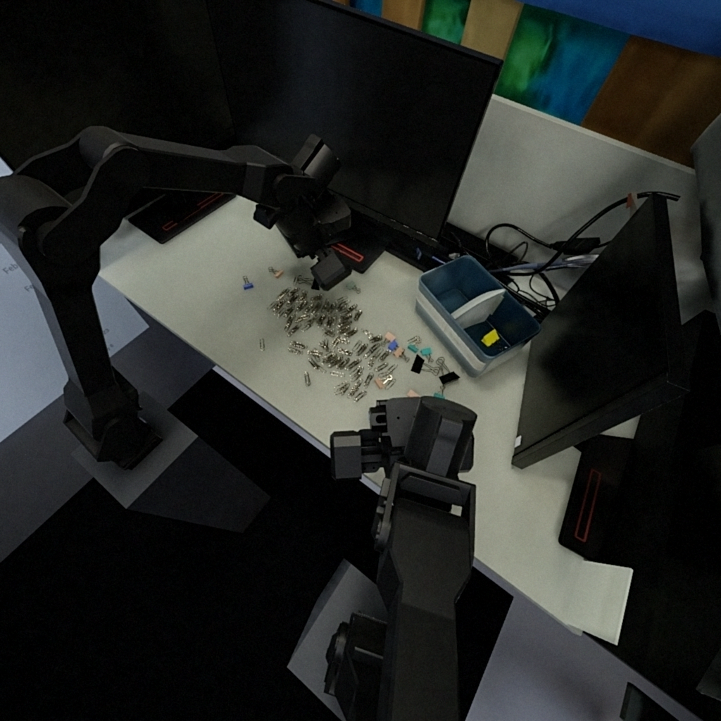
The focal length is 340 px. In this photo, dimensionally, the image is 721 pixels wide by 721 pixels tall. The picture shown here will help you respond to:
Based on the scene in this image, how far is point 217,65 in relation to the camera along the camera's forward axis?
2.268ft

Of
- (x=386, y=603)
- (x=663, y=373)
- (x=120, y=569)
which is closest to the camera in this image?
(x=386, y=603)

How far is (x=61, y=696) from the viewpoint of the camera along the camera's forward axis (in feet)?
3.081

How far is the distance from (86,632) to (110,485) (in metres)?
0.871

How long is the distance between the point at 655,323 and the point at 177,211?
93.3cm

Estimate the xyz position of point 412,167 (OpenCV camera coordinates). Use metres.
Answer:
(0.084, -0.315, 0.559)

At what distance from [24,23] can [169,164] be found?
0.391 m

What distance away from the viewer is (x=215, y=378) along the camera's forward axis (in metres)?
1.426

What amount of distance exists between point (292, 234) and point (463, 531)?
470 mm

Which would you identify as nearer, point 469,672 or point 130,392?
point 130,392

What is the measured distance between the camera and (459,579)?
0.792ft

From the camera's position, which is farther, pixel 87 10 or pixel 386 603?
pixel 87 10

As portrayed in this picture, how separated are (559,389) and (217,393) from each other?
1252 mm

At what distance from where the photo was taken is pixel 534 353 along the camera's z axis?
0.648 m

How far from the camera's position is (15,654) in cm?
97.5

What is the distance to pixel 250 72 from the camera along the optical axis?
58.6 centimetres

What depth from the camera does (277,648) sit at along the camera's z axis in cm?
101.4

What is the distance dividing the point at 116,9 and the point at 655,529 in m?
1.070

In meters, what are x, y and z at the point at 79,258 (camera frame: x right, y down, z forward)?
(-0.243, -0.088, 0.297)

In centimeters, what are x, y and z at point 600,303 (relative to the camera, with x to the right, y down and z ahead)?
(32.0, -7.7, 45.9)

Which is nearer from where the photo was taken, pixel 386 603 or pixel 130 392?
pixel 386 603

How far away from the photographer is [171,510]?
643 millimetres

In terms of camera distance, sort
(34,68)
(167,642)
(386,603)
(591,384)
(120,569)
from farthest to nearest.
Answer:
(120,569), (167,642), (34,68), (591,384), (386,603)
